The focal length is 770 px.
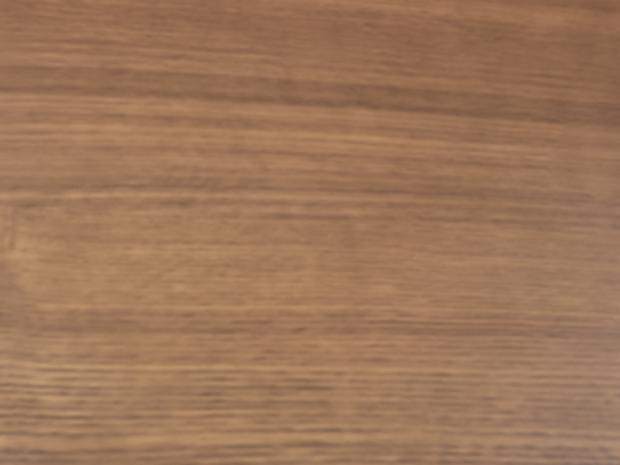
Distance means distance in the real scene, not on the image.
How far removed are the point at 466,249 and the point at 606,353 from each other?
69mm

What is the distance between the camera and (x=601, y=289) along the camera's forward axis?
336mm

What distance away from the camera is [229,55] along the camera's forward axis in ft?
1.10

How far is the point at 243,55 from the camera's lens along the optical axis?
1.107ft

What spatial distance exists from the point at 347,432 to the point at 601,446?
0.10 meters

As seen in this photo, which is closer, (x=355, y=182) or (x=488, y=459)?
(x=488, y=459)

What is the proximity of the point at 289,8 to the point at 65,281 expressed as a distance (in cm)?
16.2

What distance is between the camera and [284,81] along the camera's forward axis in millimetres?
338

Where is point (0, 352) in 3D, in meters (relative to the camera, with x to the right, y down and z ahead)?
(-0.108, 0.041, 0.257)

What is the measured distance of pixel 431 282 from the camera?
316 millimetres

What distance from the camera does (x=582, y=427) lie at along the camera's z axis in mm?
307

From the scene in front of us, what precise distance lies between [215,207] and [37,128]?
76 millimetres

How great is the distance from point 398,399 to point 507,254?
0.08 meters

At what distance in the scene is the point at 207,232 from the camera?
29.8cm

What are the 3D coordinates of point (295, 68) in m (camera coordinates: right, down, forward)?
(-0.007, -0.070, 0.342)

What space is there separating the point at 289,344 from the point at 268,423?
0.03m

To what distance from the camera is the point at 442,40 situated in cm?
37.0

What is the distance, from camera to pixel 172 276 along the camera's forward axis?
0.29m

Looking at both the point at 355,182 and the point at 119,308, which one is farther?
the point at 355,182

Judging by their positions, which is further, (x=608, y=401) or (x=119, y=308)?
(x=608, y=401)

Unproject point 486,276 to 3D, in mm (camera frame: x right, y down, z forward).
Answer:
(71, 19, 324)
